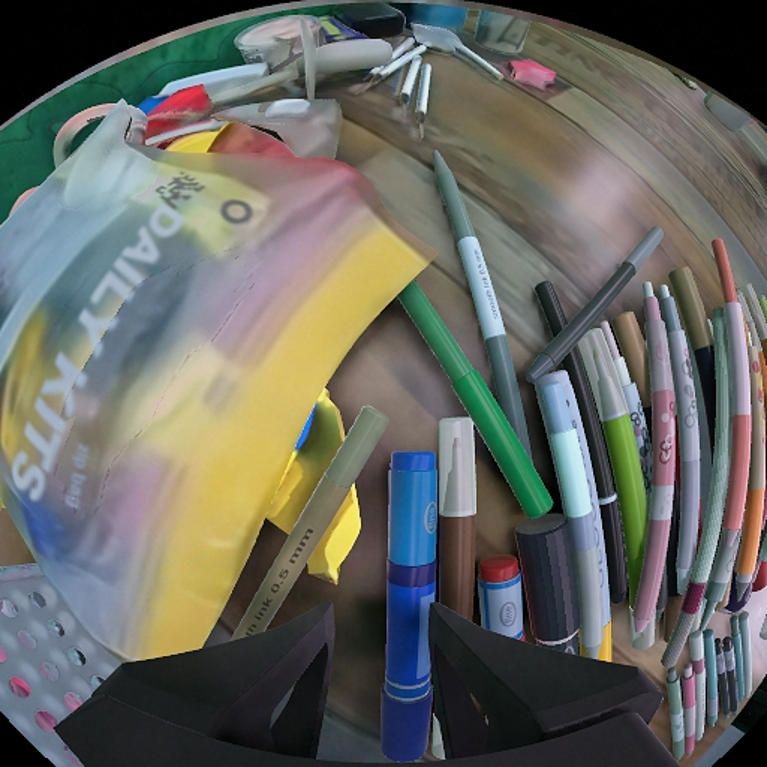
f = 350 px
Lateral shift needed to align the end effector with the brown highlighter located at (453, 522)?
Right by 2.3 cm.
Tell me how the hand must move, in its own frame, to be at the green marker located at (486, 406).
Right by 3.4 cm, up by 6.8 cm, forward by 1.3 cm.
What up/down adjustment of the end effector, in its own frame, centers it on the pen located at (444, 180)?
Up by 16.6 cm.
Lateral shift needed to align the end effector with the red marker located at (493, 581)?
Right by 3.8 cm.
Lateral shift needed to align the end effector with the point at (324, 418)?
Left by 1.8 cm.
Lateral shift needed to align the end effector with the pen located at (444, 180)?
Right by 2.8 cm.
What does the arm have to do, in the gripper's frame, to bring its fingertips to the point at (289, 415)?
Left by 2.8 cm, up by 6.5 cm, forward by 0.7 cm.
